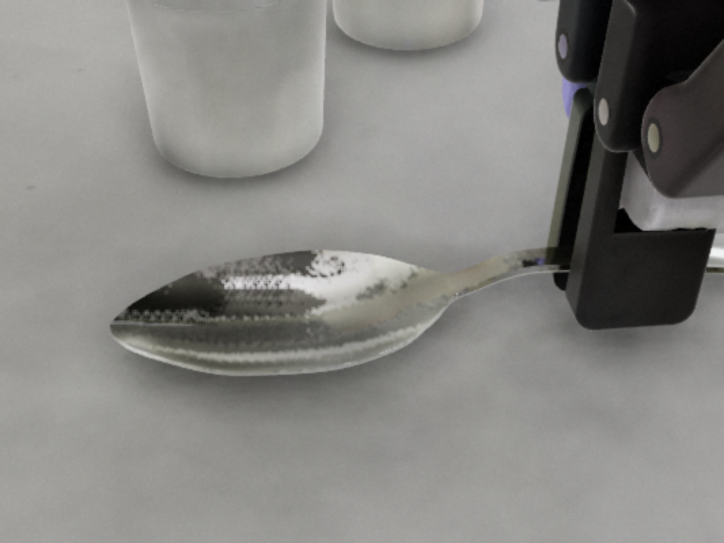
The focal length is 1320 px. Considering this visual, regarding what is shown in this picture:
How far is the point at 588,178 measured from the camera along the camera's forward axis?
212 millimetres

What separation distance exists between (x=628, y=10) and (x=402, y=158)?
10.2 centimetres

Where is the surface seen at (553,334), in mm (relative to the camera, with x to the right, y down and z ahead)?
(34, 11, 236)

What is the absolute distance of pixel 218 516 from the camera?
204 mm

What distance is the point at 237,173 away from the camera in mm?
275

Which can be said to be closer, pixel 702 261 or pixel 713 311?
pixel 702 261

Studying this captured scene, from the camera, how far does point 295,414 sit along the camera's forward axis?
0.221 m

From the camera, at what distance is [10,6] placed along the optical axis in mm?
341

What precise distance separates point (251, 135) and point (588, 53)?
0.085 metres

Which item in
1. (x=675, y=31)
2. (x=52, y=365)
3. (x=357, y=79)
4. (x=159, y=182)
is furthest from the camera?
(x=357, y=79)

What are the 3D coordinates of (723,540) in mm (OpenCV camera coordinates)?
(54, 40, 199)

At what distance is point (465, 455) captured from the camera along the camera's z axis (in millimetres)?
213

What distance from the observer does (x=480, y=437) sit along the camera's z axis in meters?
0.216

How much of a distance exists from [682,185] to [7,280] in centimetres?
13.5

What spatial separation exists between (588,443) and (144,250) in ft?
0.314

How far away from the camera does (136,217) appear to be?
26.6 cm

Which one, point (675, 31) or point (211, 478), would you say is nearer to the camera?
point (675, 31)

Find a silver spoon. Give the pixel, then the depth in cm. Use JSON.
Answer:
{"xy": [204, 311], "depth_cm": 22.8}
